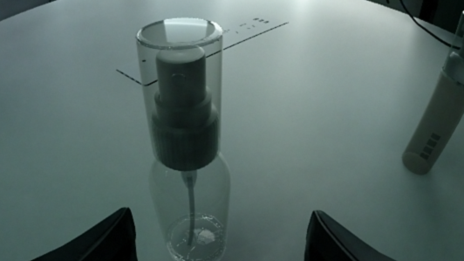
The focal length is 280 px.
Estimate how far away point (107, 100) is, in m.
0.254
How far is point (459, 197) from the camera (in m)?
0.162
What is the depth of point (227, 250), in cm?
14.3
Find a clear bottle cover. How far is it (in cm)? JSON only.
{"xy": [173, 85], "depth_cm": 6.7}
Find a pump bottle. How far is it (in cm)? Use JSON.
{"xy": [429, 127], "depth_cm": 16.2}
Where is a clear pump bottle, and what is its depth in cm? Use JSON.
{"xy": [205, 191], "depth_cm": 9.2}
